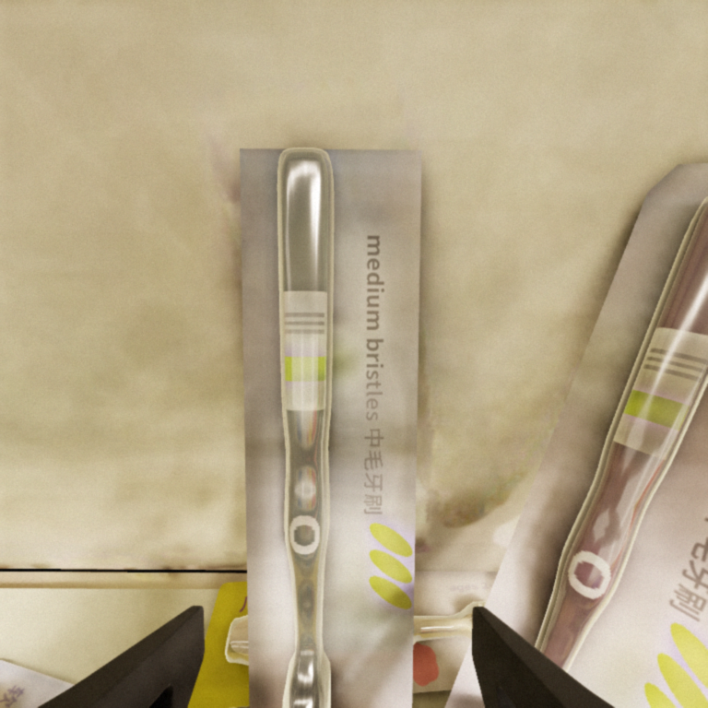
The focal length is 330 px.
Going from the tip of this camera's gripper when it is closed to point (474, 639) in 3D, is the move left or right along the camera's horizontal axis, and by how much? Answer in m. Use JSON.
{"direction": "right", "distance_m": 0.035}

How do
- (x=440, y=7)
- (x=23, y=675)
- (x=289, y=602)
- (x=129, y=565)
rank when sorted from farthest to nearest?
(x=129, y=565) → (x=23, y=675) → (x=289, y=602) → (x=440, y=7)

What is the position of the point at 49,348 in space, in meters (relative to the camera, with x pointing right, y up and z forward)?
(-0.120, 0.002, 0.128)

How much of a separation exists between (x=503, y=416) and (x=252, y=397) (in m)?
0.106

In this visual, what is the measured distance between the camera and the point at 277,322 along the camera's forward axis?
4.01 inches

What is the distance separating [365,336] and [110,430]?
12.8 cm

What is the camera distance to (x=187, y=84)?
9.2cm

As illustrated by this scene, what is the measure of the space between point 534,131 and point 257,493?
14.0cm

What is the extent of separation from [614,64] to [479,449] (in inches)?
5.44

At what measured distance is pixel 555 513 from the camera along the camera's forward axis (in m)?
0.105

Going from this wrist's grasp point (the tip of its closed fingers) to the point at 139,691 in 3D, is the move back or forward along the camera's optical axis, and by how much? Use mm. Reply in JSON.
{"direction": "back", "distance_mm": 25}

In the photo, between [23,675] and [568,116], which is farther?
[23,675]

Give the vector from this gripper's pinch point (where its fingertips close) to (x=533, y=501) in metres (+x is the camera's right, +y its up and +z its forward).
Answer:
(0.064, 0.022, 0.024)

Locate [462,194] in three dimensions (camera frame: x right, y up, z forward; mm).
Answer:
(34, 51, 104)

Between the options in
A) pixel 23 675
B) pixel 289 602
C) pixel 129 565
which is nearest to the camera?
pixel 289 602

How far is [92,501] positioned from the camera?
16.6 centimetres

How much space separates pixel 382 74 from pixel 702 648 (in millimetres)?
173

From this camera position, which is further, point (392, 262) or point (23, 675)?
point (23, 675)

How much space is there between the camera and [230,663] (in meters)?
0.155

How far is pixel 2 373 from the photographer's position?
0.133m

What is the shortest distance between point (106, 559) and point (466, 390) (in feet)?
0.727

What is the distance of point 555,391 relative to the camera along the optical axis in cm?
13.6

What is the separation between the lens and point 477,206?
0.346 ft

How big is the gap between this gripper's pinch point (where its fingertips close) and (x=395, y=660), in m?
0.043

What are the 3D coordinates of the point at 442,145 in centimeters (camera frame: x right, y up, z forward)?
(2.7, 6.3, 9.8)

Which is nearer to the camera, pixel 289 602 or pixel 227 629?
pixel 289 602

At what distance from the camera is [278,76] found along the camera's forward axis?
3.58 inches
